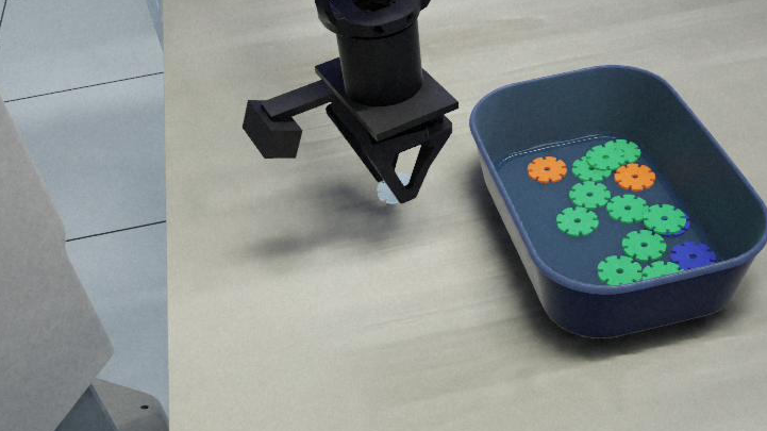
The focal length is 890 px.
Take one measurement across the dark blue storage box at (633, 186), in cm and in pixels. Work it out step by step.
Real size ≈ 17.2 cm
Endpoints: (513, 243), (721, 146)
Apparent size = sqrt((721 - 513)^2 + (243 - 146)^2) = 230 px
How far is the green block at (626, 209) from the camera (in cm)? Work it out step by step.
Real size ≈ 3.2 cm
Endpoints: (606, 209), (647, 209)
Apparent size = 647 - 606 = 41 px
Depth = focal length * real size / apparent size = 890 * 3.2 / 41 = 69.5 cm
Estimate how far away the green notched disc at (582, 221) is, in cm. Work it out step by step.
Real size ≈ 3.3 cm
Endpoints: (556, 221), (597, 221)
Apparent size = 597 - 556 = 41 px
Depth = focal length * real size / apparent size = 890 * 3.3 / 41 = 71.6 cm
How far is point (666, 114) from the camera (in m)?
0.72
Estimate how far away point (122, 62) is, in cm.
238.2
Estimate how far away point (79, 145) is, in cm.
213.8
